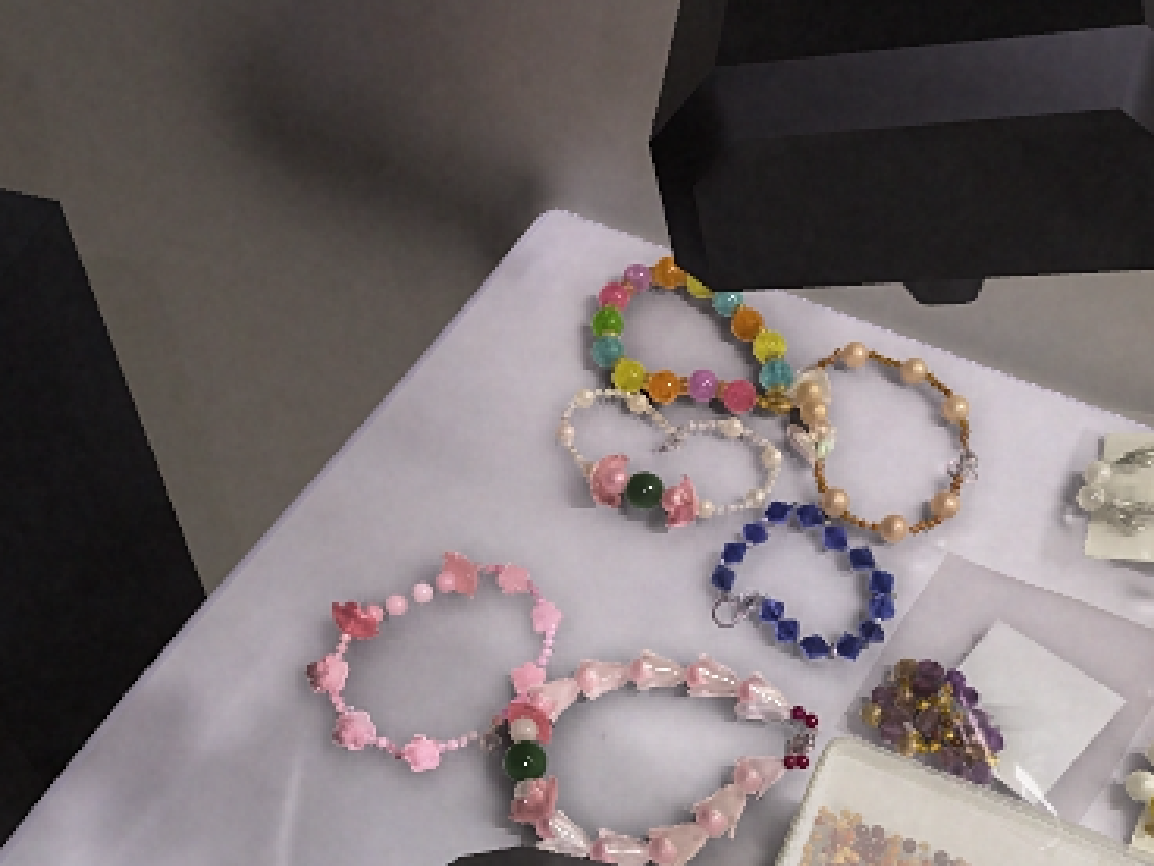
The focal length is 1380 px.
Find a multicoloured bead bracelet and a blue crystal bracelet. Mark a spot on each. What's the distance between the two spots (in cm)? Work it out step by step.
Multicoloured bead bracelet: pixel (700, 384), depth ~ 44.2 cm
Blue crystal bracelet: pixel (810, 513), depth ~ 41.4 cm
Offset across the image ~ 5.2 cm
Depth offset = 44.2 - 41.4 = 2.8 cm
Distance = sqrt(offset across the image**2 + depth offset**2) = sqrt(5.2**2 + 2.8**2) = 5.9 cm
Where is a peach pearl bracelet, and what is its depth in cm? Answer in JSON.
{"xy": [810, 384], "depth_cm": 44.1}
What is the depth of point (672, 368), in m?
0.459
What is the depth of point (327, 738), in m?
0.377
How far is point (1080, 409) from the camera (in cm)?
45.0
